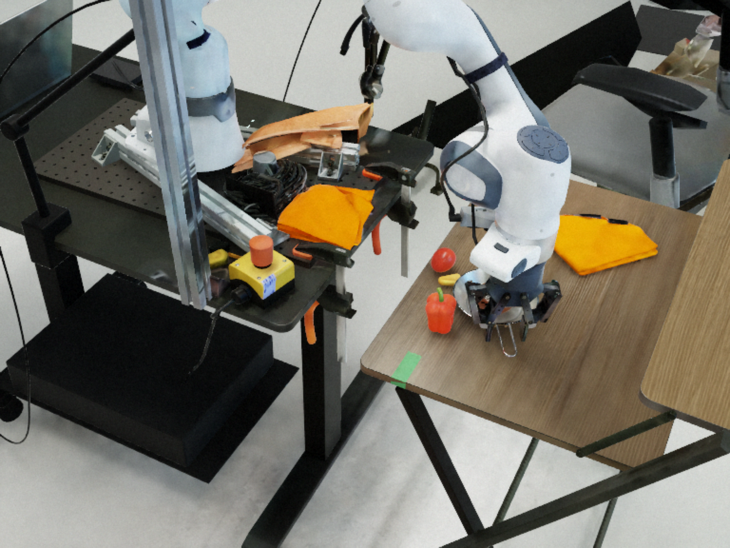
The depth of the light orange sheet @ column 360, row 116 is 178 cm.
The estimated distance from the spot at pixel column 690, row 179 to the yellow emergency stop box @ column 254, row 271 is 129 cm.
The distance separating the light orange sheet @ column 360, row 116 and the red bell pepper @ column 434, row 306 is roughly 53 cm.
